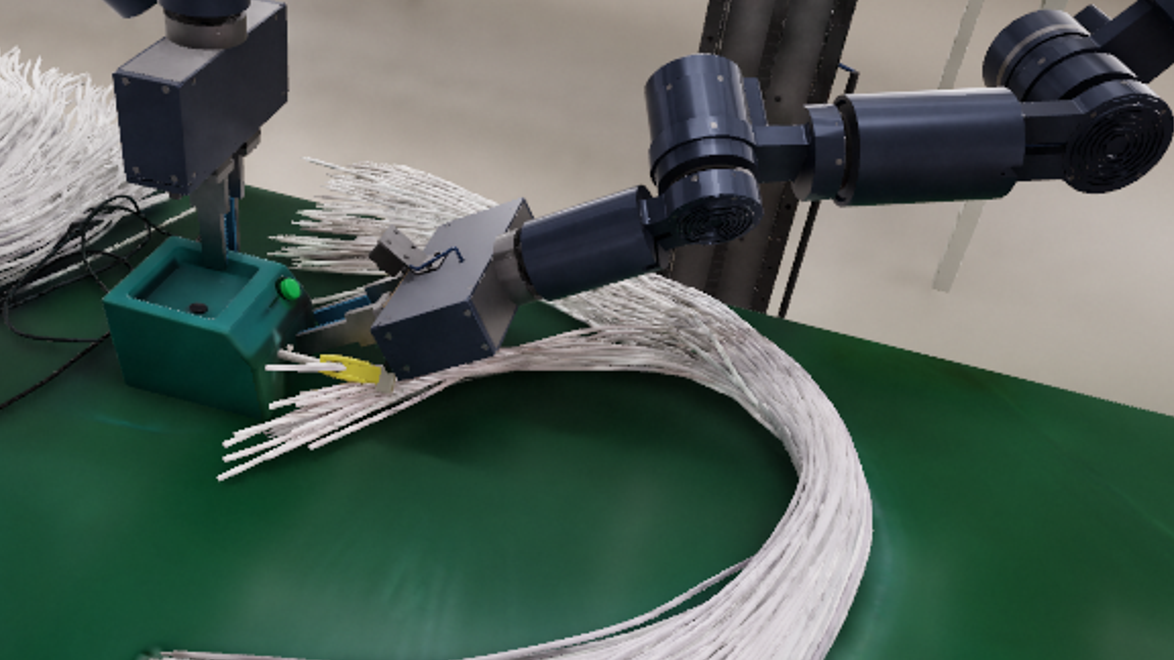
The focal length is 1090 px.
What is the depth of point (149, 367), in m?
0.76
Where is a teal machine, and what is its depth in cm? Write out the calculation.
Location: (245, 314)
Endpoints: (231, 411), (269, 260)
Apparent span = √((269 - 231)² + (411 - 260)²) = 156 px
True span ≈ 11.7 cm
Distance = focal length · true span / apparent span = 1090 · 11.7 / 156 = 81.8 cm
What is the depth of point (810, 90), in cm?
113.0
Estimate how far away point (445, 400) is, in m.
0.81
